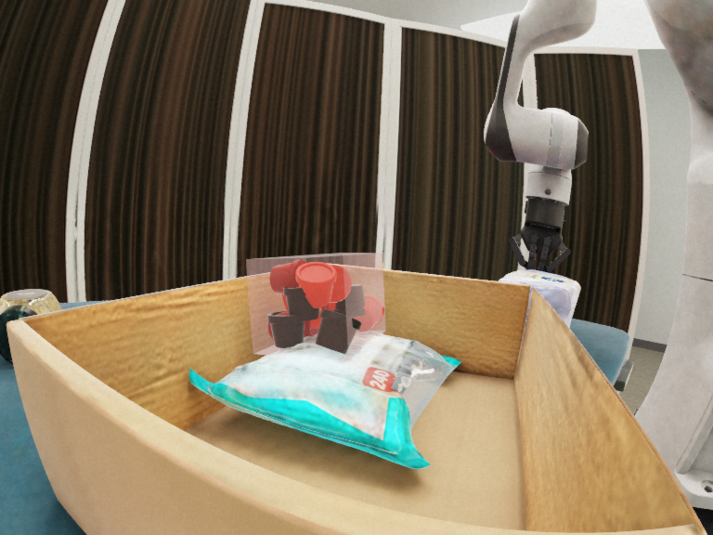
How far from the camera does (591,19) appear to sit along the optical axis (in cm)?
35.3

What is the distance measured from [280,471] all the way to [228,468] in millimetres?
169

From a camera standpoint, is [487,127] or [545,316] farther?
[487,127]

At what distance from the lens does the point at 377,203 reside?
1.24 m

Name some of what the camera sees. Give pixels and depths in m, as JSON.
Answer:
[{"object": "clear plastic container", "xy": [325, 288], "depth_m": 0.254}]

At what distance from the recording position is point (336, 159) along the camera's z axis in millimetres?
1179

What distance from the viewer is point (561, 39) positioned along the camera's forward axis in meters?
0.40

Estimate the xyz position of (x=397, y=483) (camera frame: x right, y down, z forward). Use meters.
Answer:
(0.026, 0.138, 0.197)

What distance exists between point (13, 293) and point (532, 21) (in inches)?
31.38

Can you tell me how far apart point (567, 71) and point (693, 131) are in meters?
1.29

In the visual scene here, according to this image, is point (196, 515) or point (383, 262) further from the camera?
point (383, 262)

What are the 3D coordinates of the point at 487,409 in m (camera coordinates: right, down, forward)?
(0.123, 0.132, 0.297)

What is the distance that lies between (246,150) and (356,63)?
0.52 meters

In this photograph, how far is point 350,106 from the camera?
3.829 feet

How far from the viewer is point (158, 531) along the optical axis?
71mm

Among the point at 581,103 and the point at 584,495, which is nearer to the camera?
the point at 584,495

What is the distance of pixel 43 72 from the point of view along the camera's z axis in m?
0.58

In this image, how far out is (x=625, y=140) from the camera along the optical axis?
103.6cm
